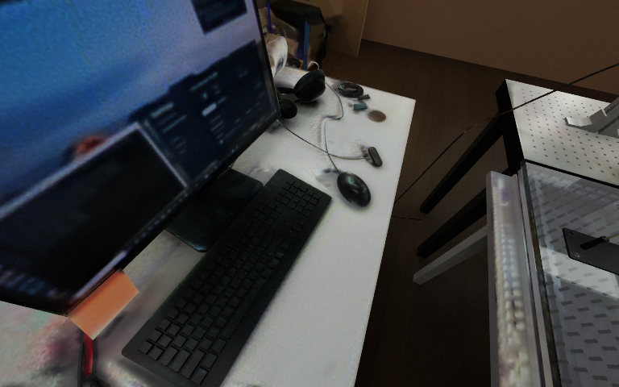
distance from the black plate @ column 578, row 247 to the keyboard @ column 205, row 326 is roughly 708 mm
The keyboard @ column 205, row 326 appears at a camera distance of 388 mm.
Ranking the point at column 228, row 322 and the point at column 193, row 219 by depth, the farther comes out as the point at column 193, row 219.
The estimated depth of the black plate @ column 578, row 247 from the camera is 451 mm.
In this image, the depth of the mouse @ column 355, row 192 is roughly 535 mm.
From the look of it, the point at column 270, row 261 is 458 mm from the camera.
From the look of it, the point at column 395, row 164 is 641 mm from the camera.
